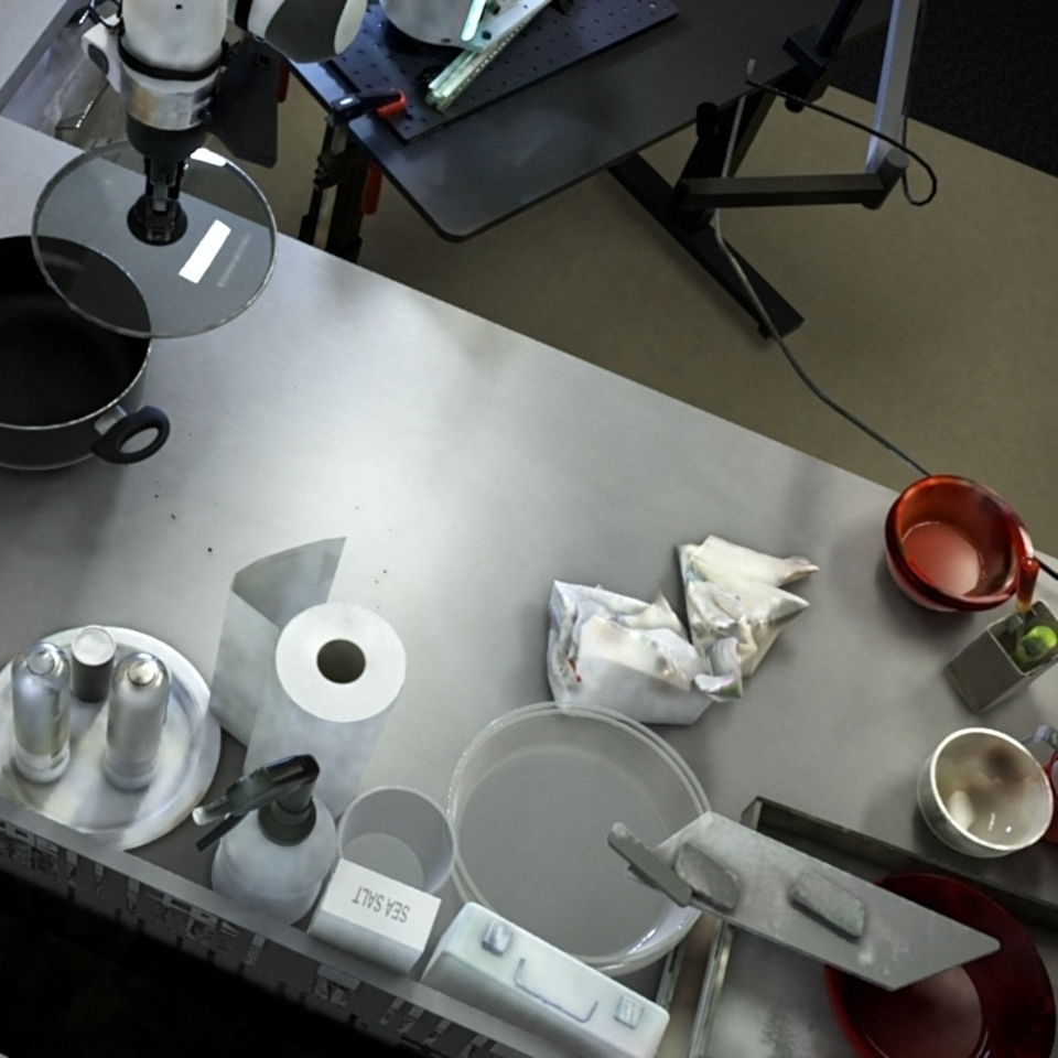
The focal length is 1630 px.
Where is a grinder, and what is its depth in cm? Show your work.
Position in the image: (129, 744)
Opposite edges: (108, 718), (162, 723)
Size in the image = √((162 − 108)² + (723 − 718)²) = 54 px
Real size ≈ 4.8 cm
Depth = focal length × real size ÷ size in the image = 1630 × 4.8 ÷ 54 = 144.9 cm
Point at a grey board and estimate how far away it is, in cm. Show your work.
Position in the image: (864, 921)
Opposite edges: (615, 823), (944, 970)
Size in the image = √((944 − 615)² + (970 − 823)²) = 360 px
Real size ≈ 32.0 cm
Depth = focal length × real size ÷ size in the image = 1630 × 32.0 ÷ 360 = 144.9 cm
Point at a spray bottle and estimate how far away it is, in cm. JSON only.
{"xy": [254, 849], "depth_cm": 139.2}
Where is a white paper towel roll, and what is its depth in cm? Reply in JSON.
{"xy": [263, 689], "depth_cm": 146.1}
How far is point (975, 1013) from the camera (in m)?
1.516
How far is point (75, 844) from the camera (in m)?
1.420
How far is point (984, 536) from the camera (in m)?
1.817
